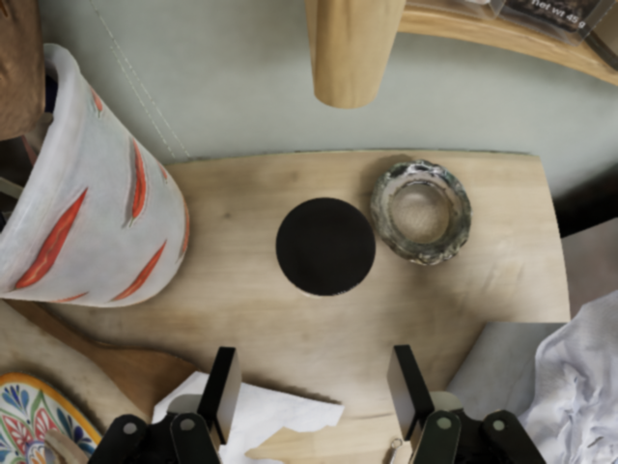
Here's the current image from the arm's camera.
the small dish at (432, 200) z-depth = 26.4 centimeters
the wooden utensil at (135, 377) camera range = 21.9 centimeters
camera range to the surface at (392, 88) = 20.1 centimeters
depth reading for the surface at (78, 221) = 11.4 centimeters
